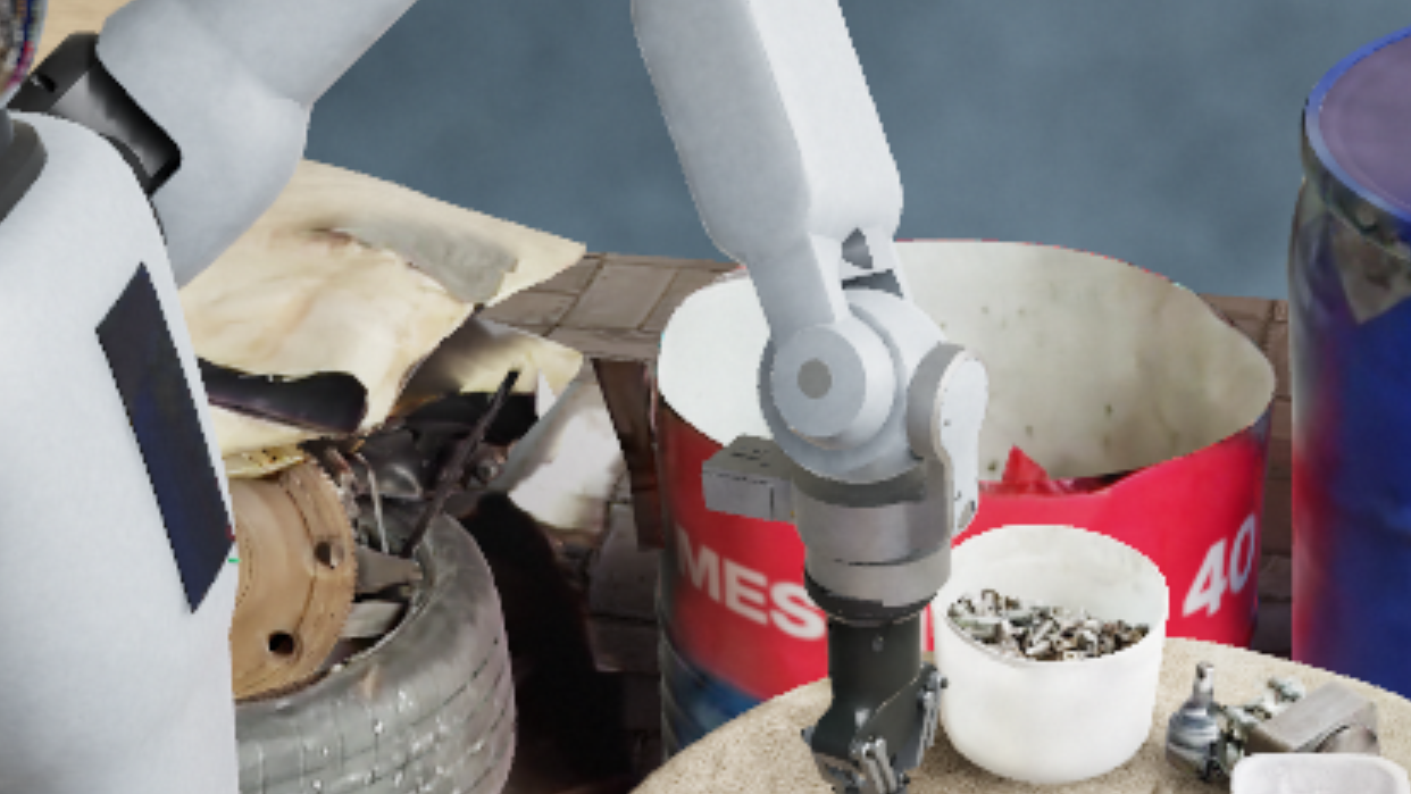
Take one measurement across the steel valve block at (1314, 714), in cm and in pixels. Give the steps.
Real span ≈ 9.1 cm
Endpoints: (1220, 730), (1376, 704)
Span in the image = √((1376 − 1220)² + (730 − 704)²) = 158 px
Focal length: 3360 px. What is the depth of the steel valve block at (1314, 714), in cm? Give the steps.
Depth = focal length × real span ÷ span in the image = 3360 × 9.1 ÷ 158 = 193.5 cm
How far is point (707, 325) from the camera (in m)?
3.248
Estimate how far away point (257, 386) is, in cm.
294.4
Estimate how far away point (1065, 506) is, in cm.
290.4
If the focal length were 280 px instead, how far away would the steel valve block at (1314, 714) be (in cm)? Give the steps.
Depth = focal length × real span ÷ span in the image = 280 × 9.1 ÷ 158 = 16.1 cm
